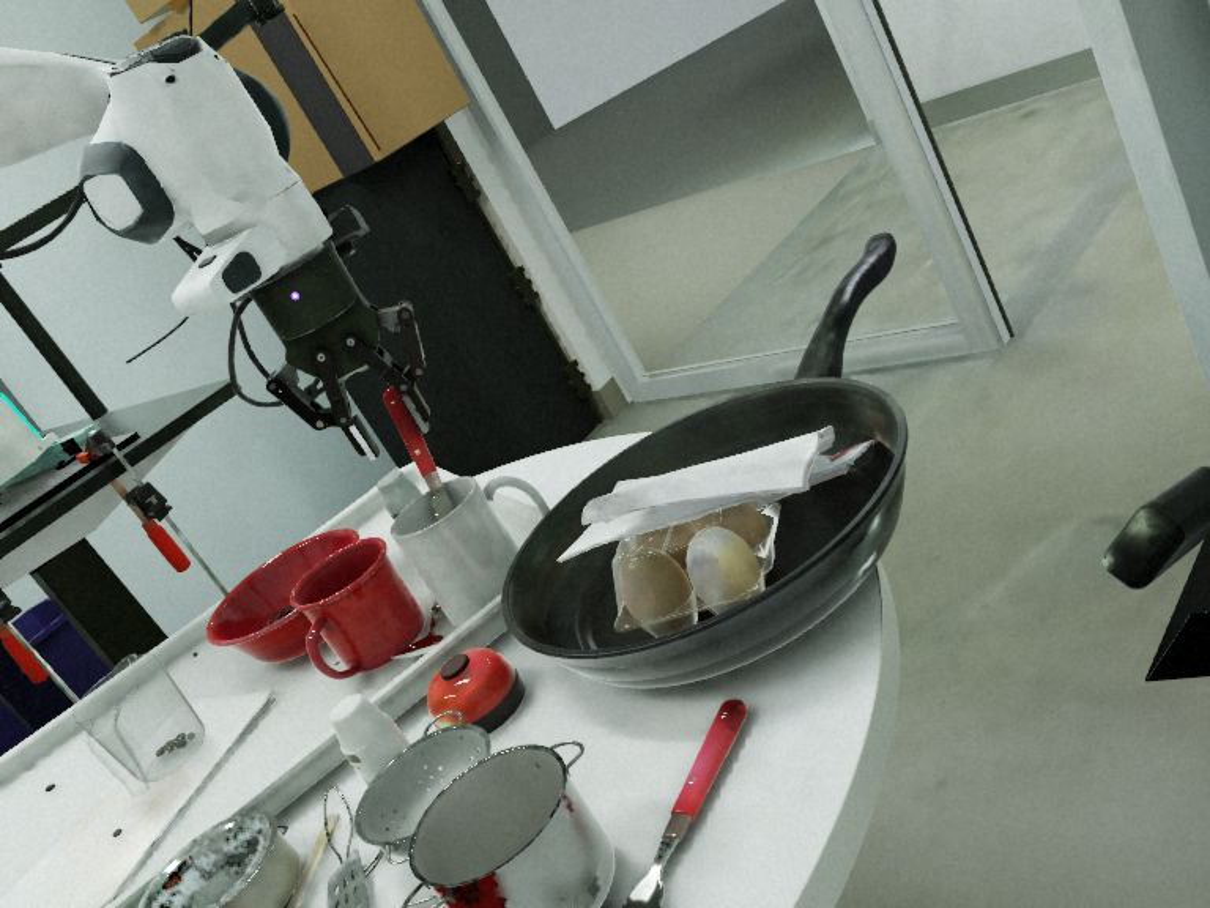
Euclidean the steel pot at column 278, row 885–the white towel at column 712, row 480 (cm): 38.0
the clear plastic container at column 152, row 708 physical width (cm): 9.3
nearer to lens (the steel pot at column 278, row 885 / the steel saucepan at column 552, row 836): steel saucepan
